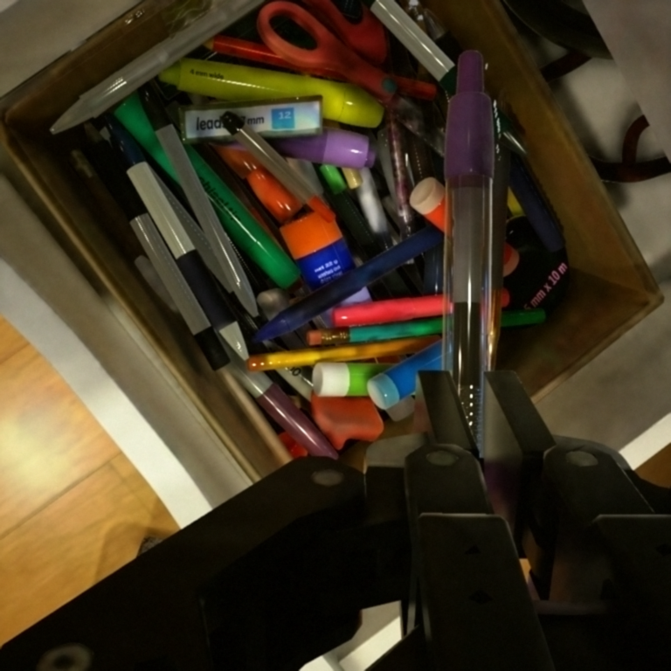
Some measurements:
distance from camera to the purple pen located at [475, 139]? Answer: 0.171 metres
How far is the scissors located at [356, 68] from me, looking through this camera? Answer: 0.366 metres
How much deeper does the yellow pencil located at [290, 358] sit in the image than the point at [543, 653]? Answer: 0.296 metres
Judging from the image, how far is the yellow pencil located at [290, 358] from the purple pen located at [475, 139]? Answer: 0.218 metres
Report the depth value at the point at [130, 265]. Answer: 0.379 metres
In this image, which is closer: the point at [442, 551] or the point at [365, 524]? Answer: the point at [442, 551]
